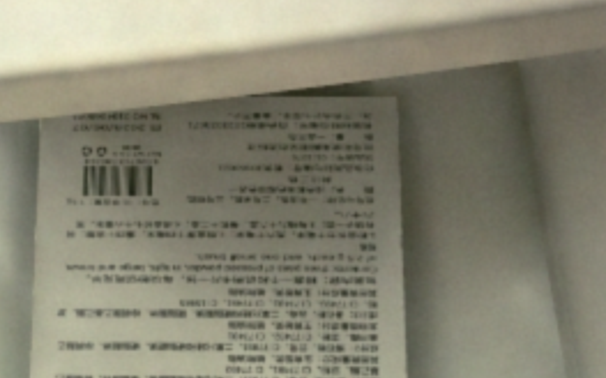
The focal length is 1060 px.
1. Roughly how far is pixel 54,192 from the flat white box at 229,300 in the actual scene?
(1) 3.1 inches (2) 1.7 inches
(2)
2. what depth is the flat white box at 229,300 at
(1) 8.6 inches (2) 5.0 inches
(1)
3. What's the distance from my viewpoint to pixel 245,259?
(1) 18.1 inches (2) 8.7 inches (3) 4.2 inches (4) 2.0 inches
(2)
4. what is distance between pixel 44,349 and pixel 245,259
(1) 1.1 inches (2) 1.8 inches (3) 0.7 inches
(2)
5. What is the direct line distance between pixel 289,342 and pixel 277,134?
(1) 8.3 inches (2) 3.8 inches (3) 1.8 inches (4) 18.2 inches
(3)
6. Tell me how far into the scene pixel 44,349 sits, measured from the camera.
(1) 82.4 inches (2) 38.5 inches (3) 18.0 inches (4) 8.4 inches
(4)
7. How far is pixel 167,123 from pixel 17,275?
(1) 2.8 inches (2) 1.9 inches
(2)
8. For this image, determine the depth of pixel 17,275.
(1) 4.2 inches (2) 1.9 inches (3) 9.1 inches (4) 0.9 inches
(3)
